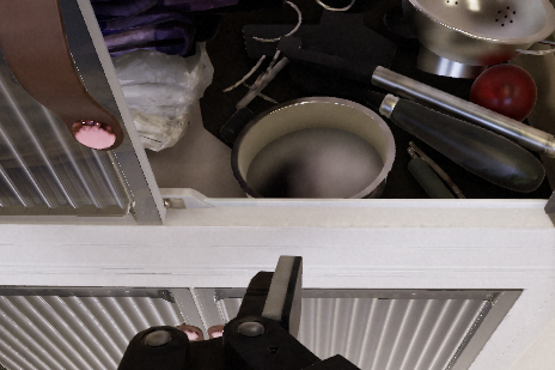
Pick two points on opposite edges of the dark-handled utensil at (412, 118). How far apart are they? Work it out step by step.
True size ~ 17.5 cm
Edges: (298, 63), (541, 181)
Size in the image = sqrt((541 - 298)**2 + (181 - 63)**2) = 270 px
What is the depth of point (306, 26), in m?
0.393
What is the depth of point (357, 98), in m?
0.331
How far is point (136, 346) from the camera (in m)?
0.103
